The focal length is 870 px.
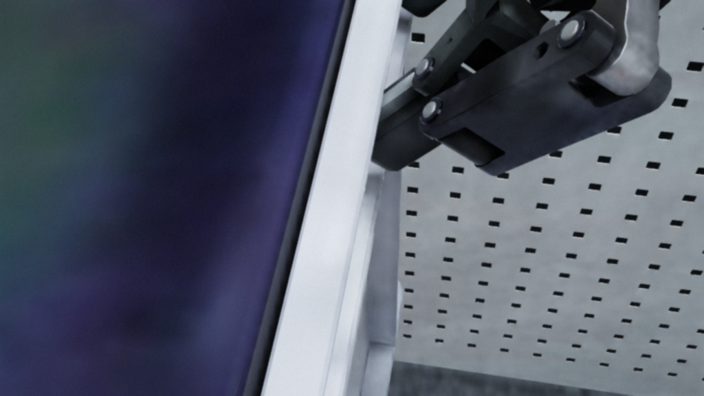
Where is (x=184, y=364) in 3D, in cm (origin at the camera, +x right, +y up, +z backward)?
(-4.2, -4.2, -22.0)

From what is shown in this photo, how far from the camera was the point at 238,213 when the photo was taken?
24.5 centimetres

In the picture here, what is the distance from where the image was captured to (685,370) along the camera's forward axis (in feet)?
3.192

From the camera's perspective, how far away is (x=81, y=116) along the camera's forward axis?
0.267m

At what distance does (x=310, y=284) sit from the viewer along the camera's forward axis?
216 mm

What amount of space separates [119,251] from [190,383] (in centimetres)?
4.5

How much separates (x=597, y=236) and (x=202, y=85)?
1.901 feet

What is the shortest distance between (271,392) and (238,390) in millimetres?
19

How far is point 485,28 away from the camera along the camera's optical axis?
0.726 feet

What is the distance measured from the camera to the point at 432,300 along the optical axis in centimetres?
93.9

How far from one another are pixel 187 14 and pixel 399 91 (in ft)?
0.289

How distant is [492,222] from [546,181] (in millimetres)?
86

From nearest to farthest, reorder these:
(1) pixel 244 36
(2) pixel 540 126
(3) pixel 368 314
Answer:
(2) pixel 540 126 → (1) pixel 244 36 → (3) pixel 368 314

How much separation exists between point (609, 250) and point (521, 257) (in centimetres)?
8.3

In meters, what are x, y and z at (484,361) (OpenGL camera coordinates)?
(0.160, -0.198, -1.047)

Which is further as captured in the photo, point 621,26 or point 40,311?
point 40,311

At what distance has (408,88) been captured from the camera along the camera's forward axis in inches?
9.49

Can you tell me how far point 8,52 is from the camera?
0.929ft

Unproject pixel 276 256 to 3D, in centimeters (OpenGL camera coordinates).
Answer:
(-2.1, -1.6, -23.9)

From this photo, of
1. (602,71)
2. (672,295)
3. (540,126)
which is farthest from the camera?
(672,295)

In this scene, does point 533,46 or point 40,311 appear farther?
point 40,311

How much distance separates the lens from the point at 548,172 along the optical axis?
716 mm

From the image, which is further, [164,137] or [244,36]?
[244,36]
